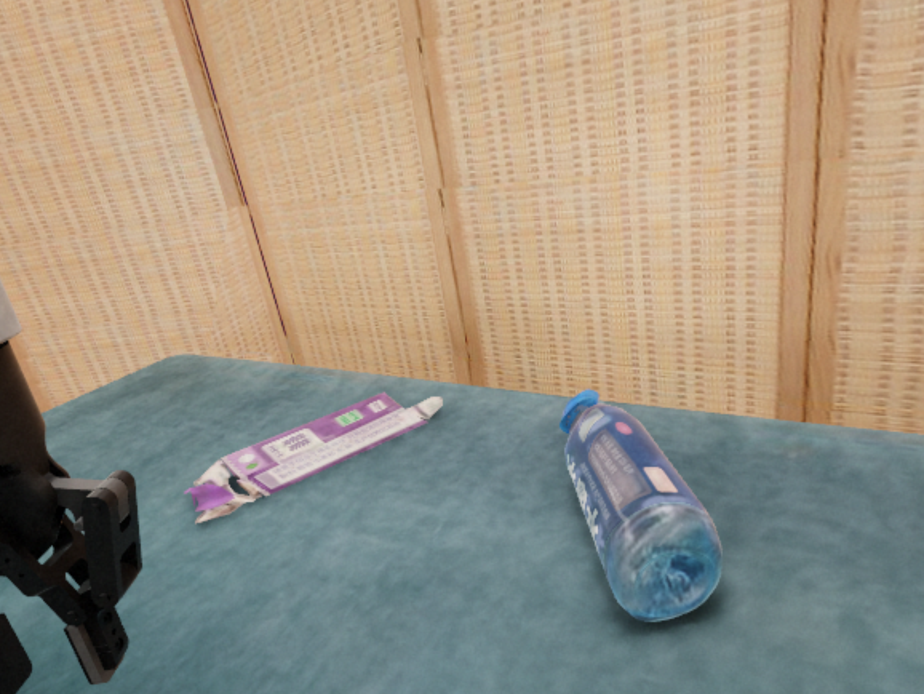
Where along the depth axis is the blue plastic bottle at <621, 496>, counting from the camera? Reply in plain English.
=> 412mm or so.
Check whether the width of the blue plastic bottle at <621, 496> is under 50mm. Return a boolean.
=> false
